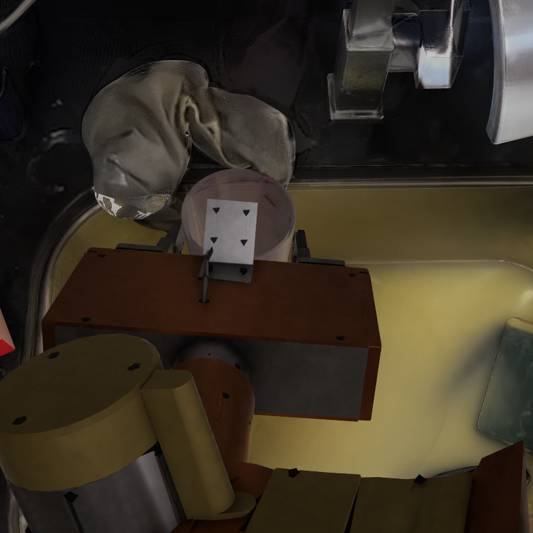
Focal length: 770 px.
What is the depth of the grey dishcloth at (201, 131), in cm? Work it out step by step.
Actual span ≈ 13.9 cm
Endpoints: (92, 172), (270, 106)
Span in pixels = √((270 − 92)² + (172 − 106)²) = 190 px
Distance from the camera = focal length × actual span ÷ span in pixels = 770 × 13.9 ÷ 190 = 56.3 cm
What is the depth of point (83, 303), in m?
0.37
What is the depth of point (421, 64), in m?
0.53
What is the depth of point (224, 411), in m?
0.30
